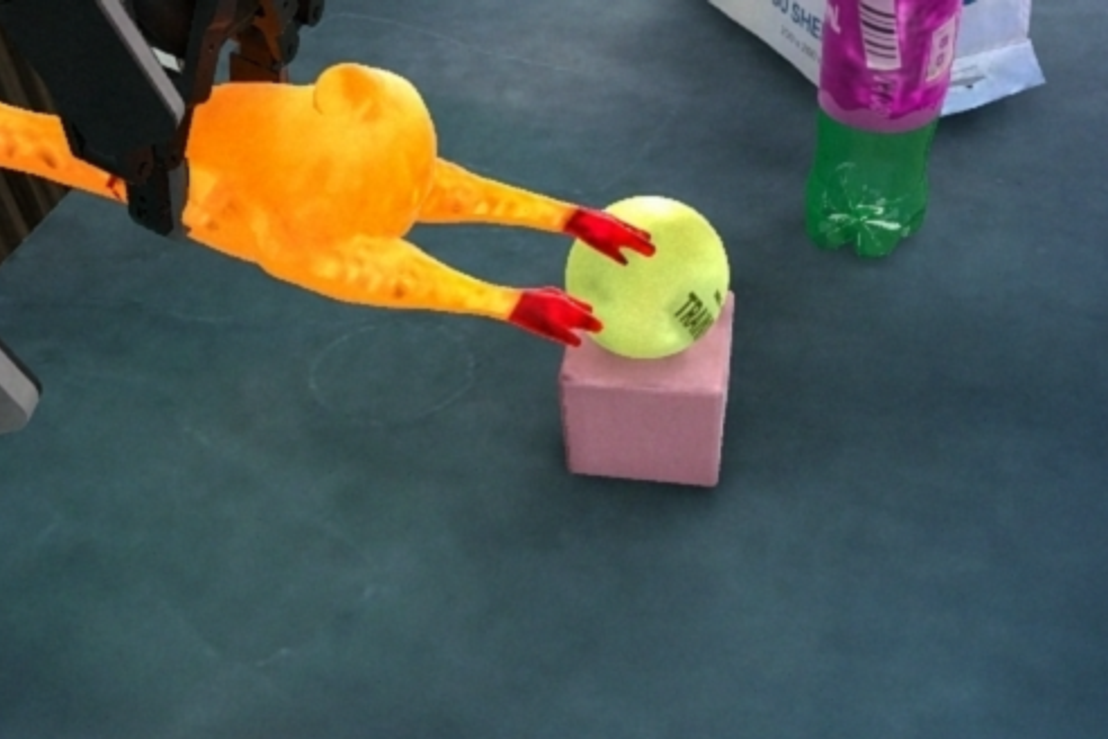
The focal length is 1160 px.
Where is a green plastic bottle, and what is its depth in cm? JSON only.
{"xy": [886, 77], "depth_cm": 55.1}
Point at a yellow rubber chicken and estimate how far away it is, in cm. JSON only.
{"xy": [311, 156], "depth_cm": 38.5}
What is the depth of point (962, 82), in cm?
72.9
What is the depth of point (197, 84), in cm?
37.7
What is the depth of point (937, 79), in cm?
55.7
